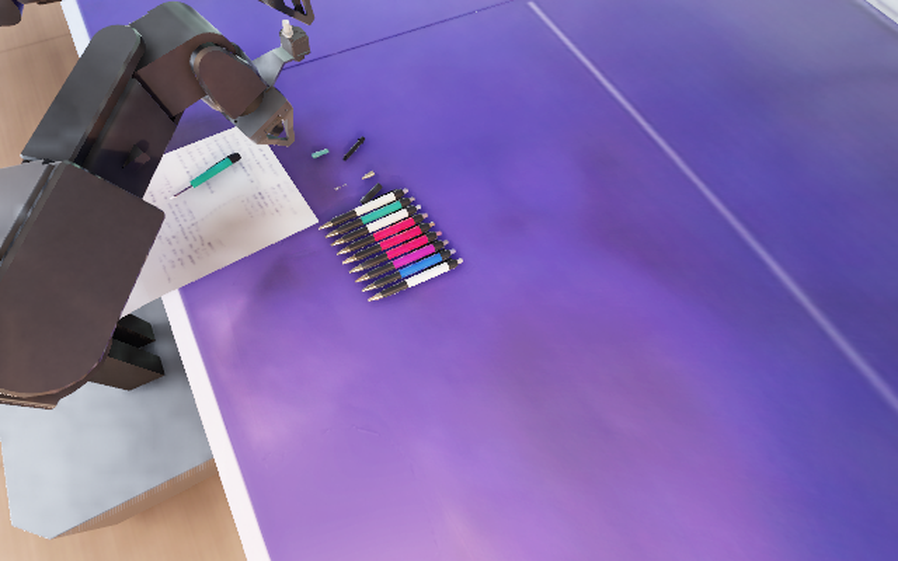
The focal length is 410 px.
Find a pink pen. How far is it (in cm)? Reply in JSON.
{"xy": [392, 229], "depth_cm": 58.2}
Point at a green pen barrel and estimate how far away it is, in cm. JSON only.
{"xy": [212, 170], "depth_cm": 59.5}
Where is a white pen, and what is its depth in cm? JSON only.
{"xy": [420, 276], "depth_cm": 55.6}
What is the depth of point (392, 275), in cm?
55.4
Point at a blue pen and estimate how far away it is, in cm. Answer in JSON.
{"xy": [441, 254], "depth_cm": 57.1}
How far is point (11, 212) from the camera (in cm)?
29.2
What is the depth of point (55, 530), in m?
0.85
